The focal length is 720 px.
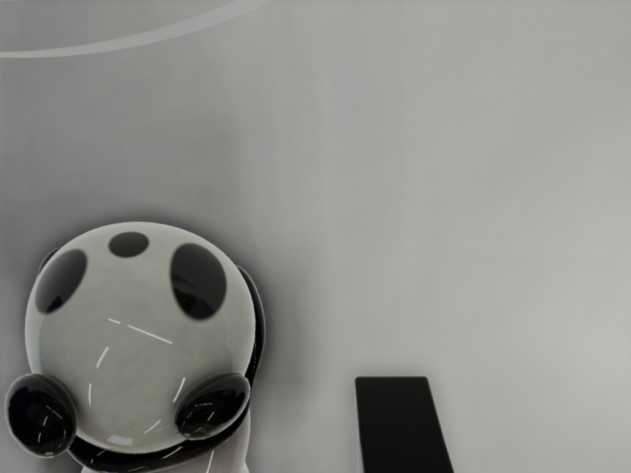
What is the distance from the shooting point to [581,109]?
7.5 cm

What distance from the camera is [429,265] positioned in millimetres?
82

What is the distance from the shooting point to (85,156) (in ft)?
0.252

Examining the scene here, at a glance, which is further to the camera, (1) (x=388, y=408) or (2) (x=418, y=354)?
(2) (x=418, y=354)

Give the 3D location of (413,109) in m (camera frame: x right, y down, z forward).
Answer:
(0.010, -0.013, 0.075)

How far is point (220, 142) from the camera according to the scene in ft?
0.251

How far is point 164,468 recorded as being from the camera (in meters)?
0.072

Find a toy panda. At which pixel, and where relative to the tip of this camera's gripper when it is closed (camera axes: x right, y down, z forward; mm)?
(158, 398), offset (8, -7, -13)

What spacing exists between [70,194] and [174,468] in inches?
1.23

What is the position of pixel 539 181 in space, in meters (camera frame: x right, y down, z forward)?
(0.024, -0.006, 0.078)

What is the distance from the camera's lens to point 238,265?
8.1 centimetres

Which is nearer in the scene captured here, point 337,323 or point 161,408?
point 161,408

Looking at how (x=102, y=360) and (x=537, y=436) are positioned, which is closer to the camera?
(x=102, y=360)

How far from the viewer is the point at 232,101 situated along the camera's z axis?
7.5 cm

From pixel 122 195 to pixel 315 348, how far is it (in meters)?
0.028

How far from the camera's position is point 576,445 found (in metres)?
0.090

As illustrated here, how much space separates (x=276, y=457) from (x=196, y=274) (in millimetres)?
36

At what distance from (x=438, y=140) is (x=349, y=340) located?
26mm
